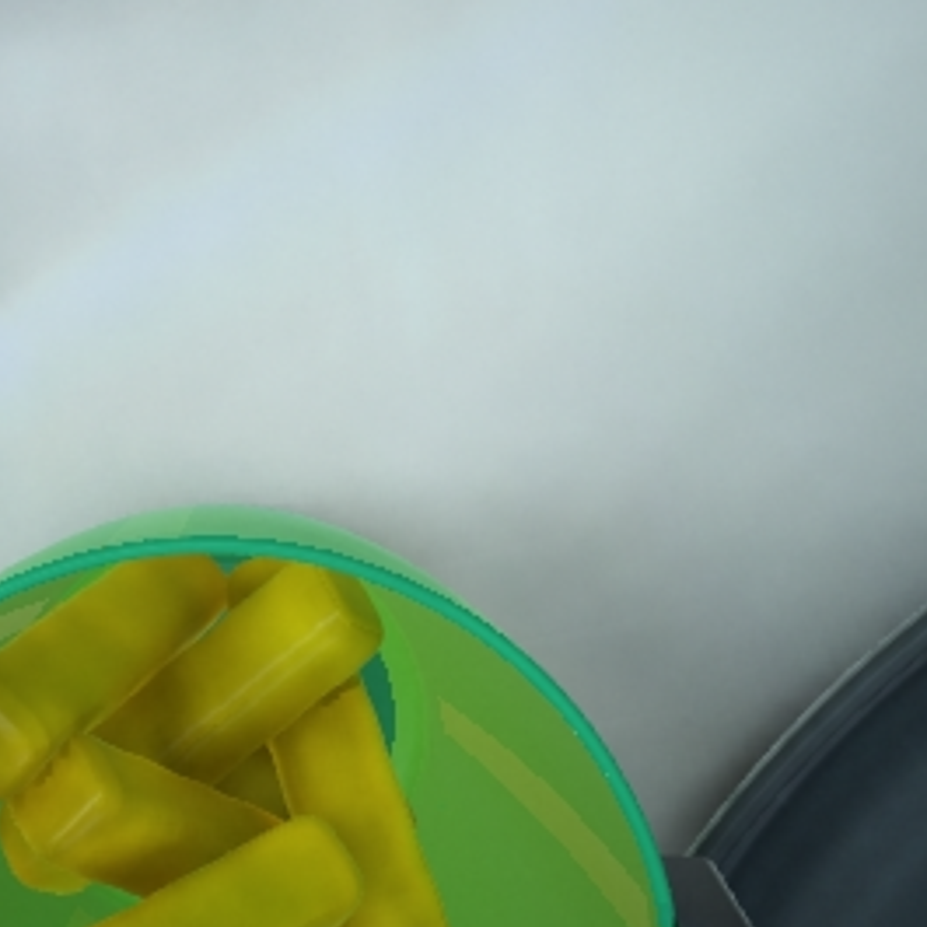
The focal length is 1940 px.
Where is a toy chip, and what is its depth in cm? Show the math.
Location: (141, 603)
Endpoints: (39, 619), (115, 709)
Apparent span = √((115 - 39)² + (709 - 619)²) = 118 px
Actual span ≈ 1.2 cm
Depth = focal length · actual span / apparent span = 1940 · 1.2 / 118 = 19.7 cm
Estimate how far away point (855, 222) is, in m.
0.226
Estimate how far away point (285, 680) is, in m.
0.202
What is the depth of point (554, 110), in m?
0.224
